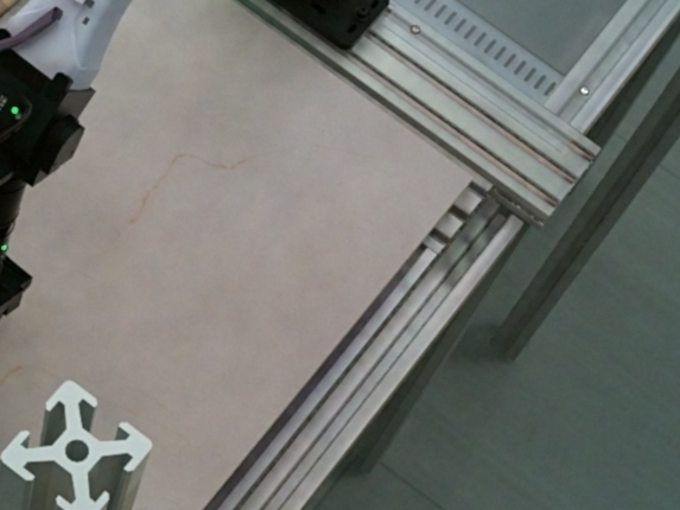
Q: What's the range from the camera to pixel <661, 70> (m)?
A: approximately 2.70 metres
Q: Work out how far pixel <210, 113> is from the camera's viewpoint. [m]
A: approximately 1.64 metres
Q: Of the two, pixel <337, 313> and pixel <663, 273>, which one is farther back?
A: pixel <663, 273>
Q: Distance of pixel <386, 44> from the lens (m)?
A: approximately 1.72 metres
